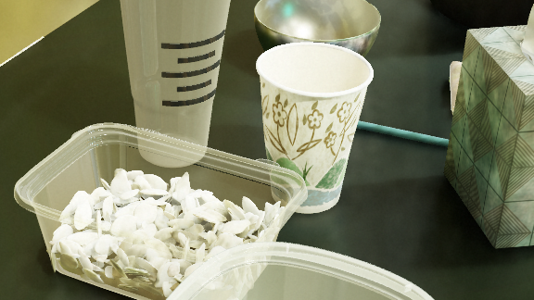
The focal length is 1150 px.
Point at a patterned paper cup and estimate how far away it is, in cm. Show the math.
Location: (322, 111)
Edges: (311, 42), (330, 208)
Size in pixels = √((330 − 311)² + (208 − 42)²) = 167 px
Actual size ≈ 13.1 cm
Distance = focal length × actual size ÷ size in pixels = 1150 × 13.1 ÷ 167 = 90.2 cm
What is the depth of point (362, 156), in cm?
98.0
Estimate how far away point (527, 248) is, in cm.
87.0
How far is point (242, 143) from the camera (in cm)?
99.5
